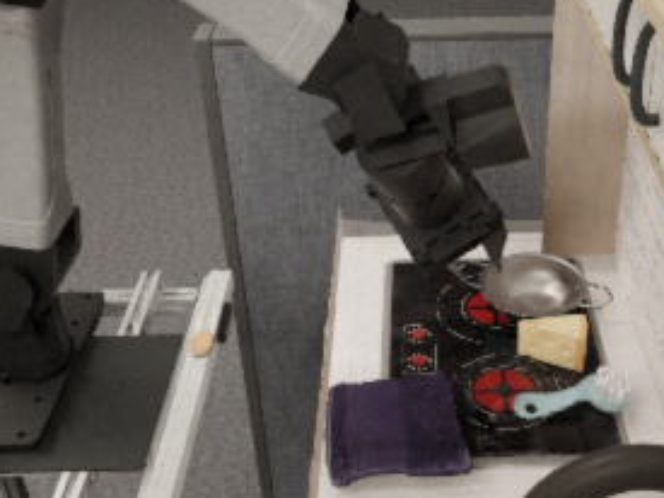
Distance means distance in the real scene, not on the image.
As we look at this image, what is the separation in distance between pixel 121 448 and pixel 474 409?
0.919ft

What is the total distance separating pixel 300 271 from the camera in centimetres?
114.9

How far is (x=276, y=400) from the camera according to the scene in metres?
1.264

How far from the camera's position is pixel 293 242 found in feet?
3.697

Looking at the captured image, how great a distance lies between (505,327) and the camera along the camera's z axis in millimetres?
872

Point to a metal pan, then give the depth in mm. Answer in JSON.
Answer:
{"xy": [520, 293], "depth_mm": 909}

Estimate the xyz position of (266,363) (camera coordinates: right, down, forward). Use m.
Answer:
(-0.081, 0.143, 1.231)

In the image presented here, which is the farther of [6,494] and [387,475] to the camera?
[6,494]

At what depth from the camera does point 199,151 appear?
258.8 cm

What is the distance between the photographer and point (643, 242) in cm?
83.3

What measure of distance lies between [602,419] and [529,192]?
363 mm

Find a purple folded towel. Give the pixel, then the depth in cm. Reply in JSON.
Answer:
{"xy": [373, 429], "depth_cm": 75.0}

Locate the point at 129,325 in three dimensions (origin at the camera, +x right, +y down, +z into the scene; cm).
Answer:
(-18.8, 7.0, 92.5)

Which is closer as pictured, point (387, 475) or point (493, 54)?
point (387, 475)

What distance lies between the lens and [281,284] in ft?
3.808

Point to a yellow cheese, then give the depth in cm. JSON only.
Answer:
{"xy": [561, 339], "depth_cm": 80.7}

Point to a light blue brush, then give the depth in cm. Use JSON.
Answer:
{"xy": [612, 390], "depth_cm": 75.5}

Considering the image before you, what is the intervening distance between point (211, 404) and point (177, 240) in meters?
0.565

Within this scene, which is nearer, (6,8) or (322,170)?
(6,8)

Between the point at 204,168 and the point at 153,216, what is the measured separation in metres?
0.243

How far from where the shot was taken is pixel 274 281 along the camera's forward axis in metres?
1.159
